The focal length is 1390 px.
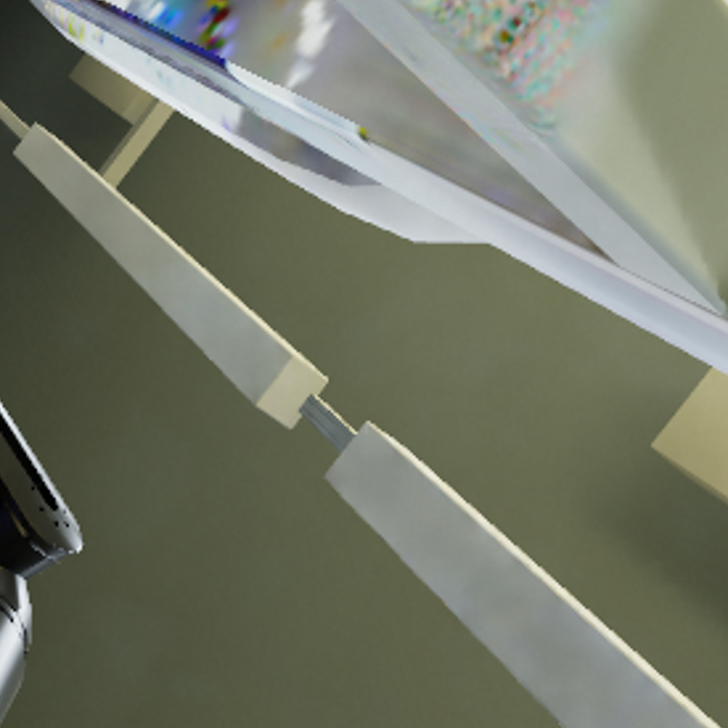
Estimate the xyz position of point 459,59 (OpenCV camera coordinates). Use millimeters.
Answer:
(16, -50, 230)

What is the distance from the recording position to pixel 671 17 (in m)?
0.24

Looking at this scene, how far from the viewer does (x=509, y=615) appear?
1.08 metres

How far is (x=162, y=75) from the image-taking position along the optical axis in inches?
28.71

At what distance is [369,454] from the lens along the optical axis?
1.30 m

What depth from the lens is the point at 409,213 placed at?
0.54 m

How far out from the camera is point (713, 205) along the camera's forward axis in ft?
0.86

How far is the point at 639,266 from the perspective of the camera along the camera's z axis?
288mm

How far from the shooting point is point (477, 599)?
43.65 inches

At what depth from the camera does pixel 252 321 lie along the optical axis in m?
1.58
